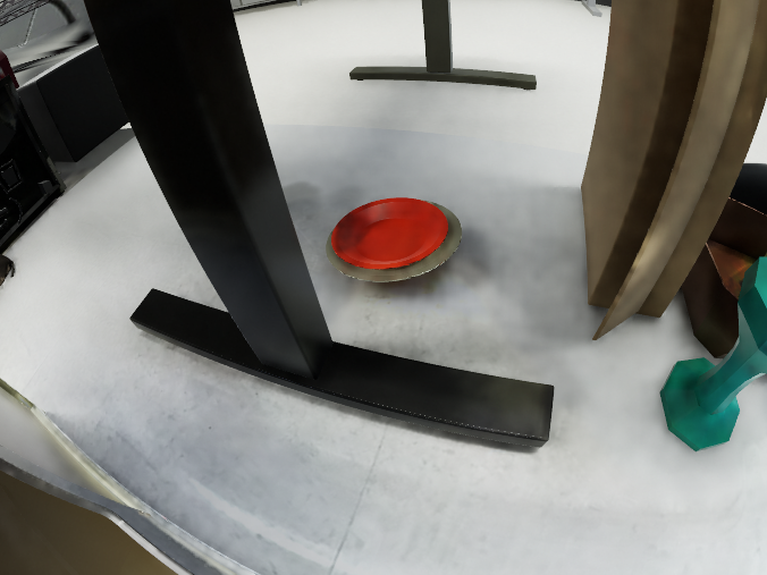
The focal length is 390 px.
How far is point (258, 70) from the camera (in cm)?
151.4
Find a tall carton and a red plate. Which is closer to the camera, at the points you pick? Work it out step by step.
Tall carton: at (675, 64), depth ~ 24.0 cm
Red plate: at (387, 239), depth ~ 59.7 cm
Depths: 24.0 < 59.7
Closer: tall carton
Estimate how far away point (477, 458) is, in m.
0.366
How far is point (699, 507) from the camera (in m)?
0.247
